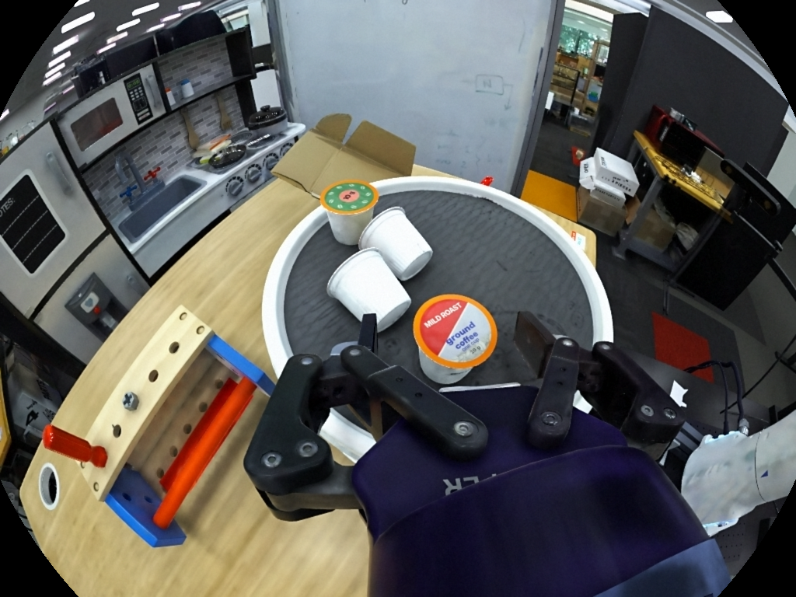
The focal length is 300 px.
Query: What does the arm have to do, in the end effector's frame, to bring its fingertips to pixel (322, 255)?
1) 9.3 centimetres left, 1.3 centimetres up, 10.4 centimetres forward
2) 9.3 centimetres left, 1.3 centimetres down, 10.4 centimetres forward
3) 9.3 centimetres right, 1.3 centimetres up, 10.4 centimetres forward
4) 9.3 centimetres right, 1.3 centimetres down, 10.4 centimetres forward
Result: 1
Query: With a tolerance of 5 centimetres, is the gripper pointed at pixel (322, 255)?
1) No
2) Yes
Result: 1
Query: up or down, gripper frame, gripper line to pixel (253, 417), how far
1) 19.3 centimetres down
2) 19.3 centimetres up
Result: 1
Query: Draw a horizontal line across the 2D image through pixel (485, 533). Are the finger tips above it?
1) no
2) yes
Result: 2
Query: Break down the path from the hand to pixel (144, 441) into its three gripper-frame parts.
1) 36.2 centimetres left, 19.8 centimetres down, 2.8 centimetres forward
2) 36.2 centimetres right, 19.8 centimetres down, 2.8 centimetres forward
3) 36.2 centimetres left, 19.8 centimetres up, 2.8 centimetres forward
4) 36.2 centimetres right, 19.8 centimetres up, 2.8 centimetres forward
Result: 1
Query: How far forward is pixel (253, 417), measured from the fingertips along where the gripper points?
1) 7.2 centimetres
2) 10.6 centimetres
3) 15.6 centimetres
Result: 2
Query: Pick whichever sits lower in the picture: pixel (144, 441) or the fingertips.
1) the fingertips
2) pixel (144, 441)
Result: 2
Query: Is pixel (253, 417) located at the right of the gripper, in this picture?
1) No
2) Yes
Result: 1
